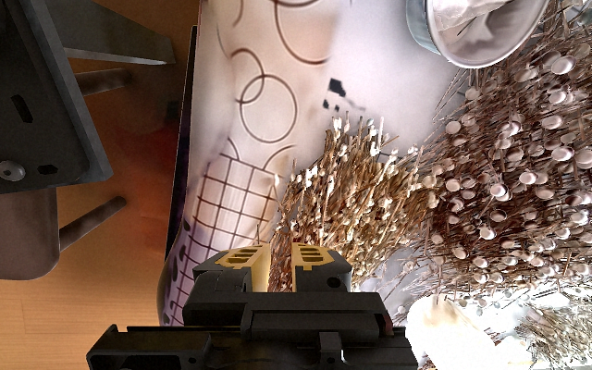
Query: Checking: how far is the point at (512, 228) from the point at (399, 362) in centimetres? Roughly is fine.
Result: 22 centimeters
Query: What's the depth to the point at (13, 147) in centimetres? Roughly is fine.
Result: 14 centimeters
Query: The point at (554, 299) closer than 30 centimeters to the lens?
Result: No
